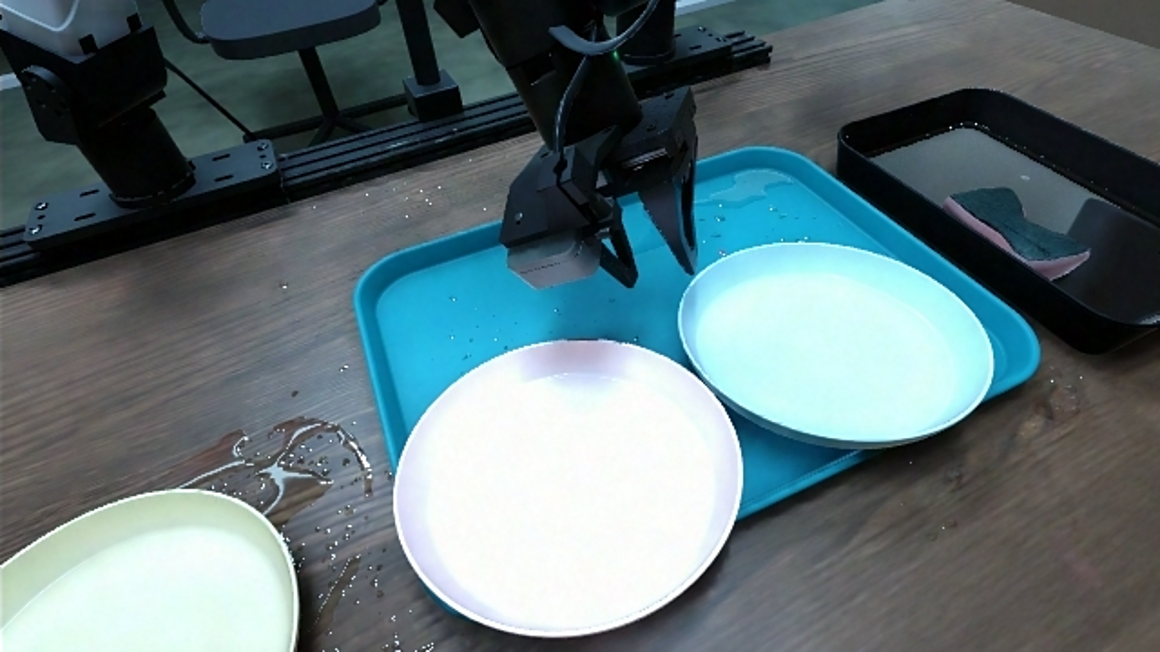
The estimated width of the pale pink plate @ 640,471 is 18.3 centimetres.
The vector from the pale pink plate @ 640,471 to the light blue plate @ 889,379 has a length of 16.5 centimetres.
